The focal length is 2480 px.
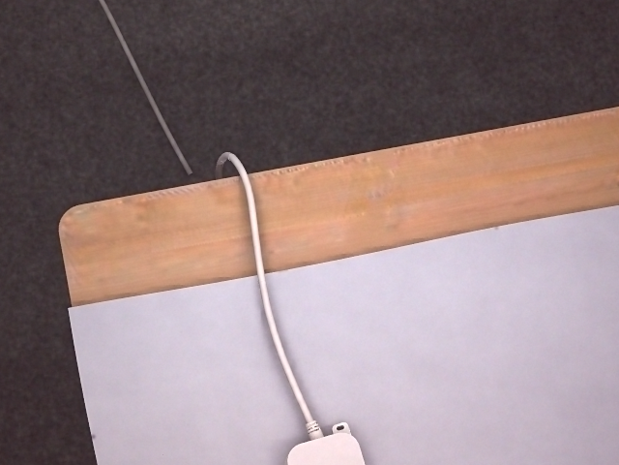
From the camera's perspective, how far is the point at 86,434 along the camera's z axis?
2.917 metres

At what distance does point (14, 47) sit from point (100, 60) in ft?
0.350

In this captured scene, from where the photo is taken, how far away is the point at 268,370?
7.426ft

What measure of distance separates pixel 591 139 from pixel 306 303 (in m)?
0.319

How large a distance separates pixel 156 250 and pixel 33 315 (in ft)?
2.212

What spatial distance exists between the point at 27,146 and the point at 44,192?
0.061 metres

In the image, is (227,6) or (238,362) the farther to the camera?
(227,6)

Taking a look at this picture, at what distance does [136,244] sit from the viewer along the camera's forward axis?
2.311 m

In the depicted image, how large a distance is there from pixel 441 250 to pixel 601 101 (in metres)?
0.798

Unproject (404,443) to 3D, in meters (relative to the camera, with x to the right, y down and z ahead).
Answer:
(0.086, 0.191, 2.250)

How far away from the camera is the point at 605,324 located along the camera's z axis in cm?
228.3

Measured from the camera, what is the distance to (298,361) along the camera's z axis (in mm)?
2266

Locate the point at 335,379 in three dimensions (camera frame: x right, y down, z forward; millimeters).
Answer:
(23, 134, 2263)

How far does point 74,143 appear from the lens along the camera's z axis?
300.9 cm

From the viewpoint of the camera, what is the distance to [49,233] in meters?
2.979

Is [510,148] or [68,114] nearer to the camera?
[510,148]

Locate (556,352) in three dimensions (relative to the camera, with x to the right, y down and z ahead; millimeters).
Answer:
(227, 110, 2275)

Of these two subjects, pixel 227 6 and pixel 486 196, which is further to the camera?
pixel 227 6

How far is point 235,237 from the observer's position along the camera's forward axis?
231.5cm

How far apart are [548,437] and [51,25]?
1.052 m

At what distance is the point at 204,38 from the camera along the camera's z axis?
304.8 cm
